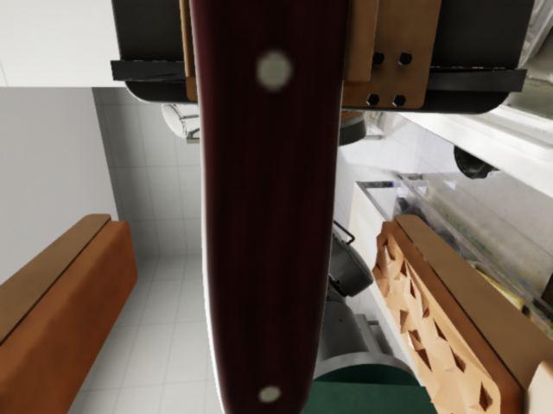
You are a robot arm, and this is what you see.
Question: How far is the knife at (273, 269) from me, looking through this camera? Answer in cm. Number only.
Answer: 7.0

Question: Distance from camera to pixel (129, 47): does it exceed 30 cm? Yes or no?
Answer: no

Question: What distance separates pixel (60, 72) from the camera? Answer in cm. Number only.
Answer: 117.4

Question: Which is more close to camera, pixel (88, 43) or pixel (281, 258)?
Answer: pixel (281, 258)

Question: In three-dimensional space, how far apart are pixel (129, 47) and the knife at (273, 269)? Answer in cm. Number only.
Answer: 10.9

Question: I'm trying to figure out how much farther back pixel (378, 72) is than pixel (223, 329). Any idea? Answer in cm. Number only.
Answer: 3.6

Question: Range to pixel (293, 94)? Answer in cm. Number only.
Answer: 5.7

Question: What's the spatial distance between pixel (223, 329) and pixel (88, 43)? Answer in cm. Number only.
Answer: 133.7

